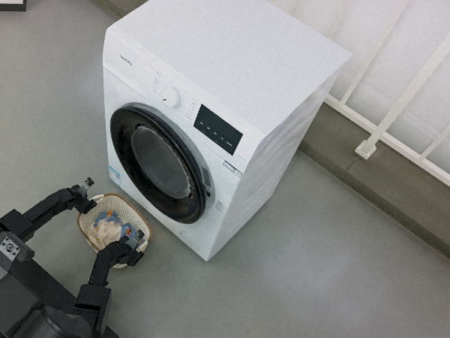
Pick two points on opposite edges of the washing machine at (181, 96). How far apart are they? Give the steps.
Real span ≈ 79.8 cm
Edge pixels: (103, 48), (289, 163)
Apparent span = sqrt((289 - 103)^2 + (163 - 48)^2) = 219 px
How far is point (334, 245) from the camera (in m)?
2.048
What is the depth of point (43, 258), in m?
1.920
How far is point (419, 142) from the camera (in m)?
2.229
